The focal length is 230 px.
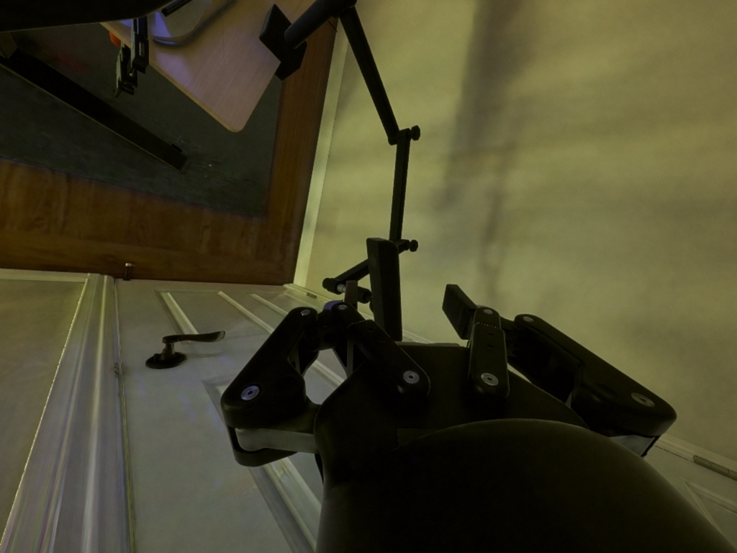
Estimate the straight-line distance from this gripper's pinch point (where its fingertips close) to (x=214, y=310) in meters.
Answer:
0.89

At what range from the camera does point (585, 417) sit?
7.6 centimetres

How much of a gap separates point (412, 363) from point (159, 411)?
1.552 feet

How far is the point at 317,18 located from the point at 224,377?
69.8 cm

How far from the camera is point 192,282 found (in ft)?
3.91

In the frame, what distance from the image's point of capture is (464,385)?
7.9 cm

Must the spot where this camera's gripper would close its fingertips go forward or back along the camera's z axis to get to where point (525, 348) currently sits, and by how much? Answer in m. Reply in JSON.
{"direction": "back", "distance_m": 0.057}

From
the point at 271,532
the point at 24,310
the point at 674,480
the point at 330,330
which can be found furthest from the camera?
the point at 24,310

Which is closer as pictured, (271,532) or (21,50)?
(271,532)

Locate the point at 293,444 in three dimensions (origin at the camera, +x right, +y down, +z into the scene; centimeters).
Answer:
(-2.3, 5.1, 6.9)

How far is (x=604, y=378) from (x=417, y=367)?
2.68 inches

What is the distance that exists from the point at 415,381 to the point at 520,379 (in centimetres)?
4.3

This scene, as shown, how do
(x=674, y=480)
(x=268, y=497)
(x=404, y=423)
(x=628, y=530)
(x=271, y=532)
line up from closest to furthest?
1. (x=628, y=530)
2. (x=404, y=423)
3. (x=271, y=532)
4. (x=268, y=497)
5. (x=674, y=480)

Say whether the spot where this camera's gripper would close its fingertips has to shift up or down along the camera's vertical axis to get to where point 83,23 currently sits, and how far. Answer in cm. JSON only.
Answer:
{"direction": "up", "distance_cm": 6.5}

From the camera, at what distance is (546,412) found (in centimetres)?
7.0

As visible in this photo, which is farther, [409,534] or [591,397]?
[591,397]

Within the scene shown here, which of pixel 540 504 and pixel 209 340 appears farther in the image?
pixel 209 340

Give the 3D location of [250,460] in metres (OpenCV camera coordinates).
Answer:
(-0.037, 0.058, 0.071)

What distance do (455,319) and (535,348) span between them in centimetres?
4.2

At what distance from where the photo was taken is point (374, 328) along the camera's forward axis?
94 millimetres

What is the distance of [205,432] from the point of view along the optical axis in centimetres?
33.0

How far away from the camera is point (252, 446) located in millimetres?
69

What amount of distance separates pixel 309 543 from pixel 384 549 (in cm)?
32.3

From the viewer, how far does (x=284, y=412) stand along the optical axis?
68 mm

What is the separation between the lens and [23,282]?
0.74 meters

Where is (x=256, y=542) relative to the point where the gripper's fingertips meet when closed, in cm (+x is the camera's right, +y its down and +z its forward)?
(-13.4, 25.0, 4.9)

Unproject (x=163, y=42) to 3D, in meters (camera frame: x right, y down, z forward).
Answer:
(-0.321, -0.367, 0.353)
